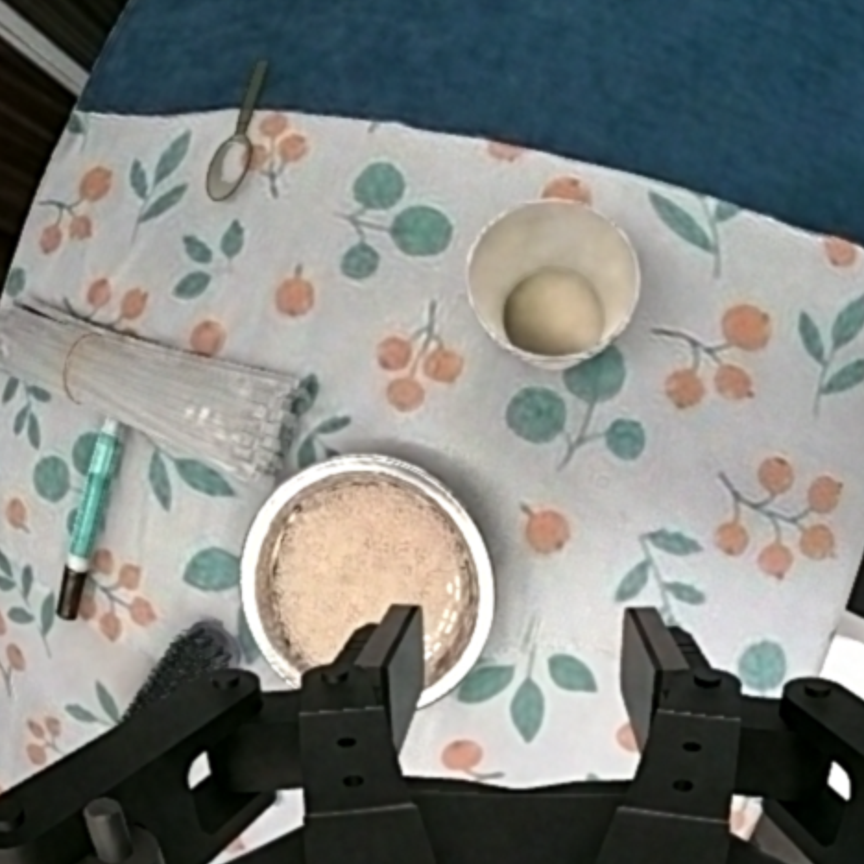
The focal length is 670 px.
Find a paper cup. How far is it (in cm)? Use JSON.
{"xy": [543, 252], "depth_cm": 32.0}
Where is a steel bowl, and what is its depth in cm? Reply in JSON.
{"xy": [460, 654], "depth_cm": 32.0}
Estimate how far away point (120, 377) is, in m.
0.336
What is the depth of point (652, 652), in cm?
12.2
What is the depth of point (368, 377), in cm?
36.3
